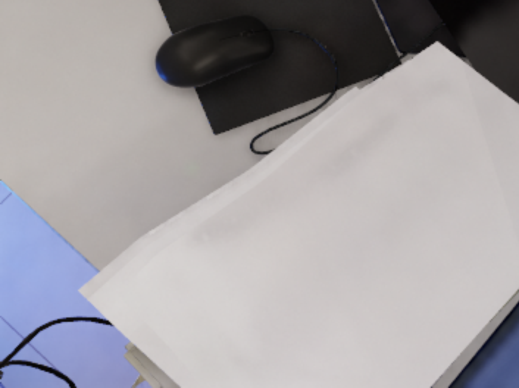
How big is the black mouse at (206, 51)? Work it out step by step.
Actual span ≈ 11.8 cm
Endpoints: (157, 71), (267, 27)
Span in the image = √((267 − 157)² + (71 − 27)²) = 118 px
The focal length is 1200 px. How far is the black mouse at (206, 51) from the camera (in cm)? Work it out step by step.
Distance = focal length × actual span / span in the image = 1200 × 11.8 / 118 = 120.0 cm
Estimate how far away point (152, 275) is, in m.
1.036
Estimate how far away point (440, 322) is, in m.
1.043
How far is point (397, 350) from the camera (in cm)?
103.3
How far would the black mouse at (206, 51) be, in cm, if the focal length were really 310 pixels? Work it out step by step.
Distance = focal length × actual span / span in the image = 310 × 11.8 / 118 = 31.0 cm
